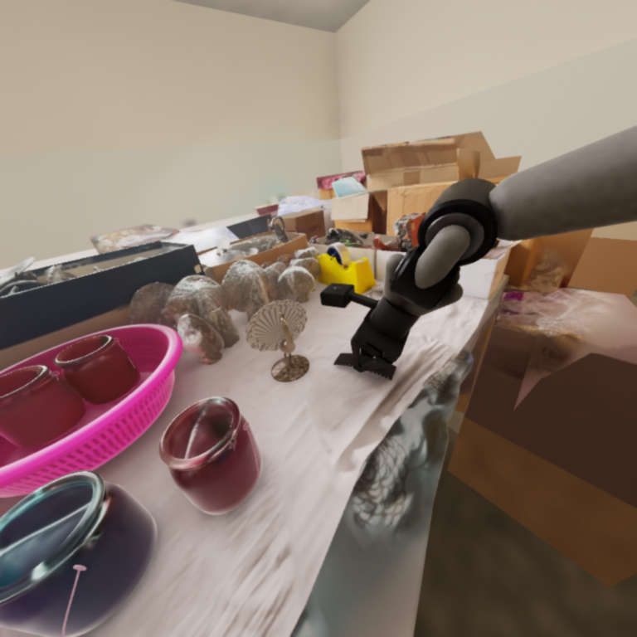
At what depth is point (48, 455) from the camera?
0.757ft

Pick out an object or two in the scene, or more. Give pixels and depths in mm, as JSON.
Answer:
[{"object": "red glass jar", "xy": [230, 462], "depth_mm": 219}, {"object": "brown carton", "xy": [556, 412], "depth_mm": 539}, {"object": "peacock ornament", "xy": [280, 323], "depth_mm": 404}, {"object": "plastic wrap", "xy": [585, 326], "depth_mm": 471}, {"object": "blue glass jar", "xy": [96, 543], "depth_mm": 175}]

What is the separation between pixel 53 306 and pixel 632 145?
71.5 centimetres

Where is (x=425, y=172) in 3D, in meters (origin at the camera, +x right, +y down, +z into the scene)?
(0.436, -0.599, 0.945)

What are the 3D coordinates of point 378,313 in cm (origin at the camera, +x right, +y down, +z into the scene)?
(8.2, -0.7, 31.5)

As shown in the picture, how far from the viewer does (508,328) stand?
555 millimetres

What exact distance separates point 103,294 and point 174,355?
25.0 centimetres

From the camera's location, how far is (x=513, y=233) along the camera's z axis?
18.6cm

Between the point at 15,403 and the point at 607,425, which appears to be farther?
the point at 607,425

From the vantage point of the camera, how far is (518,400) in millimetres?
584

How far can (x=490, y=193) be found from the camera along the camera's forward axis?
7.59 inches

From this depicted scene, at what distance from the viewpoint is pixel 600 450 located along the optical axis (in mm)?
509

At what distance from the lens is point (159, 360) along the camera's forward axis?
458 mm

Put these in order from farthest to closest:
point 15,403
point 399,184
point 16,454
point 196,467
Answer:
point 399,184 > point 16,454 > point 15,403 > point 196,467

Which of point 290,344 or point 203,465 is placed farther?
point 290,344

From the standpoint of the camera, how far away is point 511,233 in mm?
186

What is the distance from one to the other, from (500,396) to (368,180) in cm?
100.3

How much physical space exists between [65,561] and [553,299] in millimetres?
889
